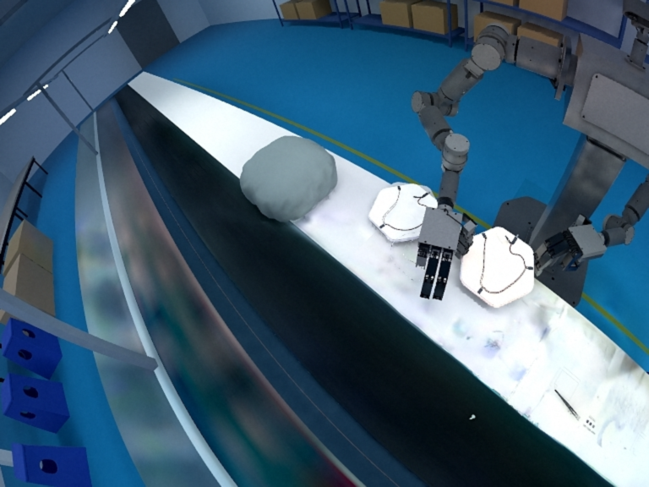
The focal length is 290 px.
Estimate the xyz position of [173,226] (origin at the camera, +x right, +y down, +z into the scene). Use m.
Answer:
(-0.680, -0.078, 1.192)

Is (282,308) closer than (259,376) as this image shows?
No

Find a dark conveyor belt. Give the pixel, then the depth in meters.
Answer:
(421, 431), 0.591 meters

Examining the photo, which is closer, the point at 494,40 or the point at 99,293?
the point at 494,40

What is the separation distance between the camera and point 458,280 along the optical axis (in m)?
0.769

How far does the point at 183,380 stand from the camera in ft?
2.647

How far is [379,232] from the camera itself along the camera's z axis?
918 mm

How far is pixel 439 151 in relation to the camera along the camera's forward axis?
6.537 feet

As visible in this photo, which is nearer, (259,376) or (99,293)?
(259,376)

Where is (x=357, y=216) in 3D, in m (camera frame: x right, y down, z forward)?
(0.109, -0.092, 0.972)

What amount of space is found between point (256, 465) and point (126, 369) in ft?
2.094

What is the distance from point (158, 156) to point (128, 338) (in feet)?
3.878

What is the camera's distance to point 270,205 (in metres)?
0.946

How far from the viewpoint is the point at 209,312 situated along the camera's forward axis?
0.918m

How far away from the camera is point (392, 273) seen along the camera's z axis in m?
0.834

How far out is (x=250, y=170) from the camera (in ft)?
3.316

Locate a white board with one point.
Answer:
(508, 264)

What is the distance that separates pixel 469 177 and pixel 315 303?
1.538 meters

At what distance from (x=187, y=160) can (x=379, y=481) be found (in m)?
1.666
